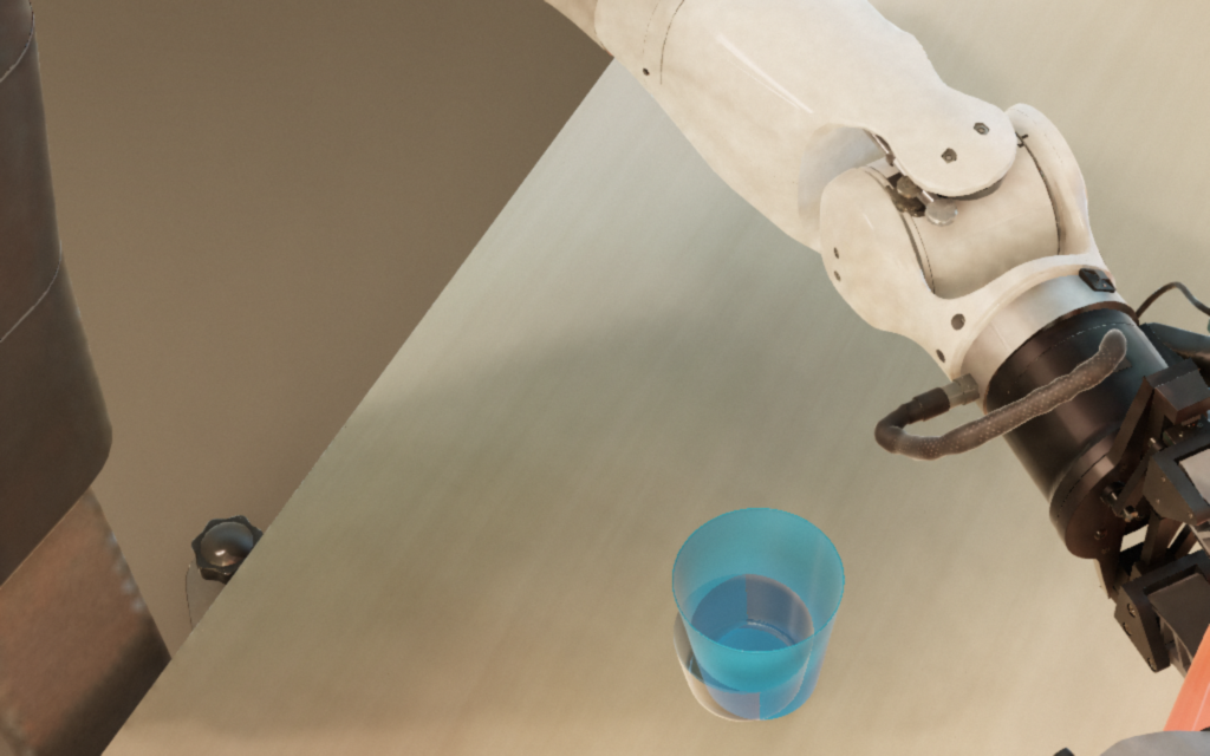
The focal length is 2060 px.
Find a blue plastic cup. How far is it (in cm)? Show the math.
Pixel: (745, 663)
Edge pixels: (758, 507), (758, 720)
Span in the image = 720 - 507 = 213 px
True span ≈ 10.1 cm
Depth = focal length * true span / span in the image = 2060 * 10.1 / 213 = 97.7 cm
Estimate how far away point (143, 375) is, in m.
2.11
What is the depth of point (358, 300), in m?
2.15
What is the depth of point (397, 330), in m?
2.12
